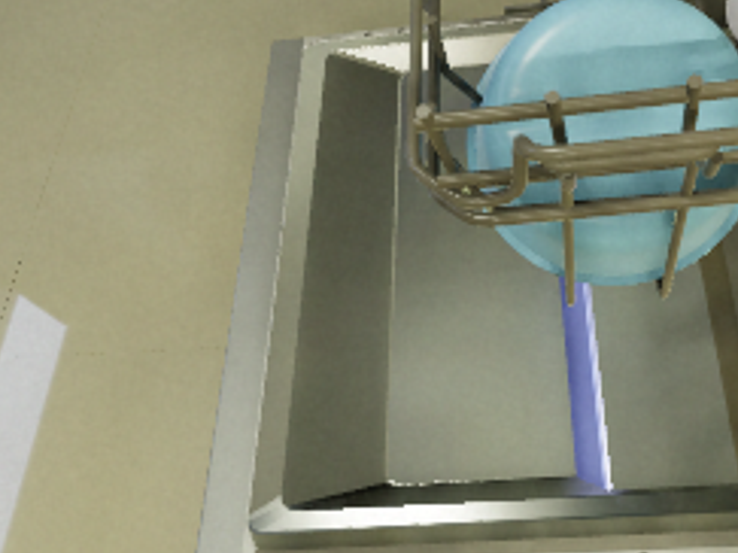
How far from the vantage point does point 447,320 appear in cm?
67.5

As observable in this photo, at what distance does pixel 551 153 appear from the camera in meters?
0.177

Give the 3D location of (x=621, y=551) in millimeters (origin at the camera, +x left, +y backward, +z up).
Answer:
(-190, -552, -202)

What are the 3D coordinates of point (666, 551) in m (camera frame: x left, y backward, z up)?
(-0.222, -0.543, -0.201)

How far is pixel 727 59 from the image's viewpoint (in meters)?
0.237

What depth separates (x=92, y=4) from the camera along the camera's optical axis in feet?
4.138

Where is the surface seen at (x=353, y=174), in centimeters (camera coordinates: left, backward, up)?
(0.7, -76.1, 10.2)

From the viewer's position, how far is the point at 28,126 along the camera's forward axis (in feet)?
3.807

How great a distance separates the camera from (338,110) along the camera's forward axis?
0.798 metres

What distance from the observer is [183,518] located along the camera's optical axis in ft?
2.709

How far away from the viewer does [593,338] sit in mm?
614

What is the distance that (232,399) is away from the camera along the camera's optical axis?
0.698 meters
